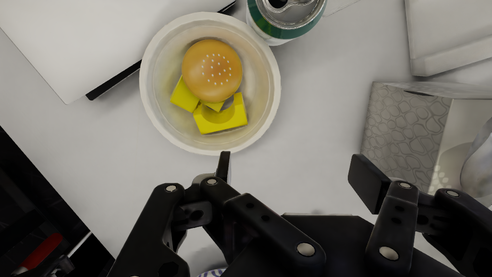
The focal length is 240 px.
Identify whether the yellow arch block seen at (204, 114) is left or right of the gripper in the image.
left

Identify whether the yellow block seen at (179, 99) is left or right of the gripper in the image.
left

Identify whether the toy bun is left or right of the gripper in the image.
left

